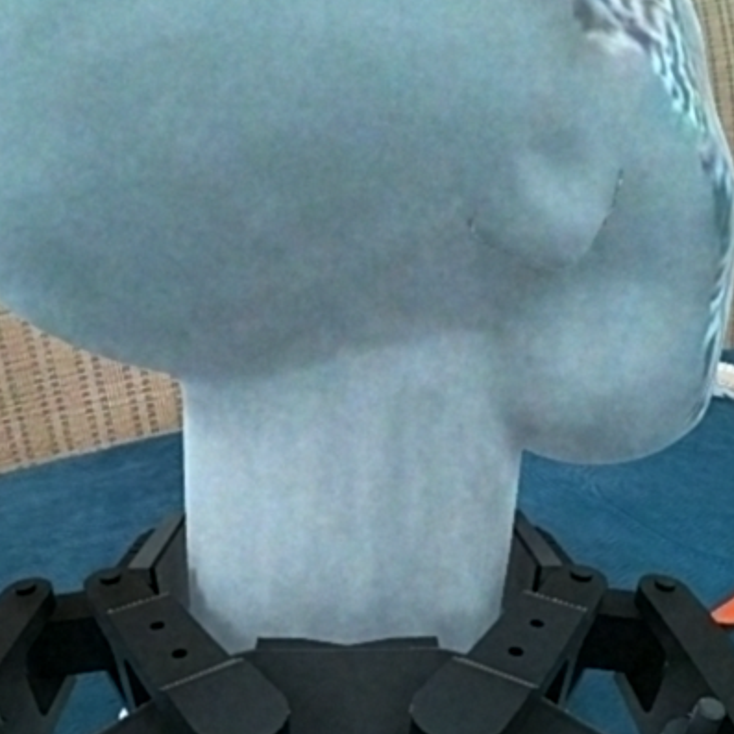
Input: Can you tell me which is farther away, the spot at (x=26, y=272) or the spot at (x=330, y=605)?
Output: the spot at (x=330, y=605)
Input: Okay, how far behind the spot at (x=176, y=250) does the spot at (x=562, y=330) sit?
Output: 22mm
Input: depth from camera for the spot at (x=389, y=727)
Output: 59mm
